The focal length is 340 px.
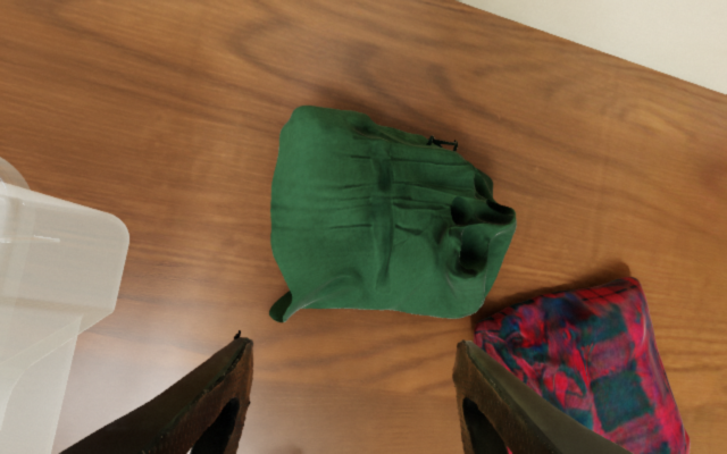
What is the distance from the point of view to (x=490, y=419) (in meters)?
0.07

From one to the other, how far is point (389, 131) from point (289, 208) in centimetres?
9.8

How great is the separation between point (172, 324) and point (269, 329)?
2.80 inches

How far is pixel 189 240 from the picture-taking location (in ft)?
0.85

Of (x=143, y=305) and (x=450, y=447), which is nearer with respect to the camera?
(x=143, y=305)

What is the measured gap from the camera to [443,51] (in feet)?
1.01

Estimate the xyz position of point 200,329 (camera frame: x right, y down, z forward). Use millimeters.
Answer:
(-124, 78, 257)

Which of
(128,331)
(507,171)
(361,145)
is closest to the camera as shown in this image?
(361,145)

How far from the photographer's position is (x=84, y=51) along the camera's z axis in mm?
249

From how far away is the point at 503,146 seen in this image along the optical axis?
0.32 metres

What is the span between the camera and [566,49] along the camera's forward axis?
13.17 inches

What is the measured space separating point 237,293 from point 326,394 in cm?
10.9

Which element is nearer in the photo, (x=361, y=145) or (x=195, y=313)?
(x=361, y=145)

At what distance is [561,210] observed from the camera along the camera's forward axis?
12.86 inches

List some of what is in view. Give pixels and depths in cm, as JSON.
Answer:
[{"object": "green folded cloth", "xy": [392, 229], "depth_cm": 23.9}]

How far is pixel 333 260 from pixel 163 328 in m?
0.14

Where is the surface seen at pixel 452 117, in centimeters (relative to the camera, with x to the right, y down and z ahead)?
(8.1, -9.9, 30.7)

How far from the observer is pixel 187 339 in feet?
0.84
